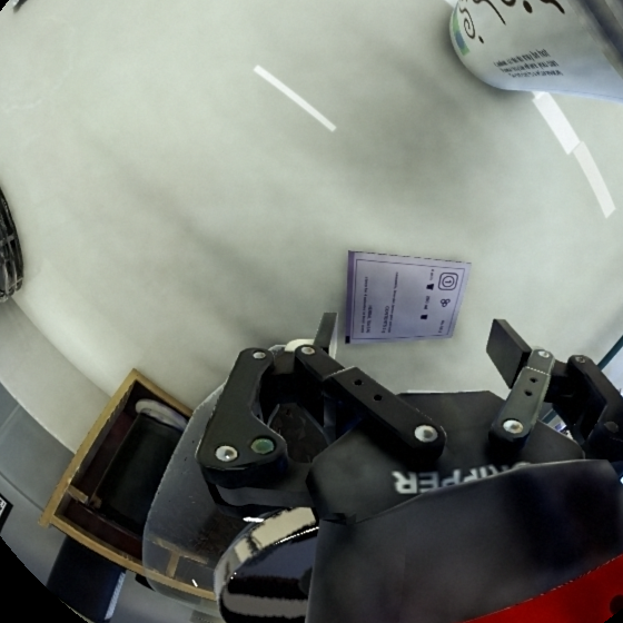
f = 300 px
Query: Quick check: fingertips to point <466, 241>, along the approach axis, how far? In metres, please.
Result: 0.018 m from the fingertips.
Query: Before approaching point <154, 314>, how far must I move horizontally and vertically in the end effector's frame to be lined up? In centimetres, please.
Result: You'd move 20.2 cm to the left and 1.8 cm down.
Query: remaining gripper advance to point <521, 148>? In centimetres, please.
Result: About 0.6 cm, forward only.
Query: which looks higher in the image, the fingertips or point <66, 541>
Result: In the image, the fingertips appear higher than point <66, 541>.
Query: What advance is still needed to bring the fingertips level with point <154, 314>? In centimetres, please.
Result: About 3.2 cm along the axis.
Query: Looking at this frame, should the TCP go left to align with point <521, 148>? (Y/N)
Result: N
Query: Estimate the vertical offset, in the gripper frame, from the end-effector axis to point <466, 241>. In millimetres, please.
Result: Move the gripper 46 mm up.
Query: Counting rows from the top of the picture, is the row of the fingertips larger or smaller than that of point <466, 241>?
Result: The row number is larger for the fingertips.
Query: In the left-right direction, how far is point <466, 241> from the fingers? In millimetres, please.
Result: It's 33 mm to the right.
